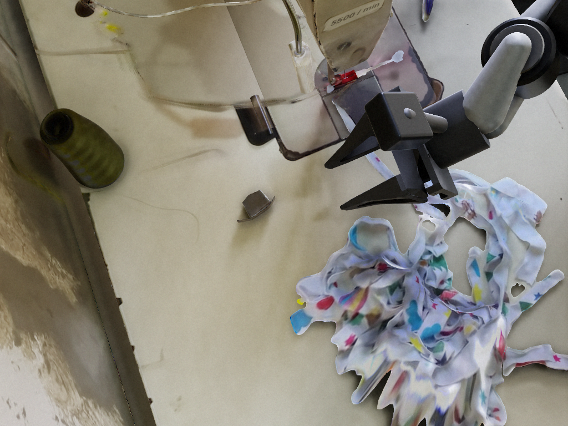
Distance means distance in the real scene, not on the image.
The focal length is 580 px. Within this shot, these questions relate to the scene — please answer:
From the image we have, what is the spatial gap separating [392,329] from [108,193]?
0.342 metres

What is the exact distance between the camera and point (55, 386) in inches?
19.22

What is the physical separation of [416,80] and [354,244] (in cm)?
19.8

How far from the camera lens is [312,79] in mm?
483

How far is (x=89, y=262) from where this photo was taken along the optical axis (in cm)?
68.3

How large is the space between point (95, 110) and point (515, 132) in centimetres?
47.0

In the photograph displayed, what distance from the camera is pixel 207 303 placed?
0.609 m

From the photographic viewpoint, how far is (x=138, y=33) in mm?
695

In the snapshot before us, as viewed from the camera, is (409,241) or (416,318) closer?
(416,318)

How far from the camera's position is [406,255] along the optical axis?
59.8cm

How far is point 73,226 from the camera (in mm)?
682

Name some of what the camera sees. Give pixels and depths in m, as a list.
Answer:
- small metal bracket (259, 203): 0.621 m
- printed fabric strip (531, 356): 0.556 m
- olive green thread cone (94, 146): 0.587 m
- cream gooseneck lamp (303, 63): 0.443 m

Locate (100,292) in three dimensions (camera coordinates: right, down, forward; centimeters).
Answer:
(-21.5, 9.3, 67.8)

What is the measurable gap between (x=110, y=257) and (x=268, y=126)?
0.225 m

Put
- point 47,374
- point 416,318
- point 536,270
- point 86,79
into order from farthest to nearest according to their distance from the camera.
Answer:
point 86,79 → point 536,270 → point 416,318 → point 47,374

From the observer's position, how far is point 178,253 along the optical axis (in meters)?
0.625

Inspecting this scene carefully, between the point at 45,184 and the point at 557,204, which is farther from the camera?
the point at 45,184

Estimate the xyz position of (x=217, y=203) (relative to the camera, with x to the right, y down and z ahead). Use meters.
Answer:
(-0.073, -0.011, 0.634)
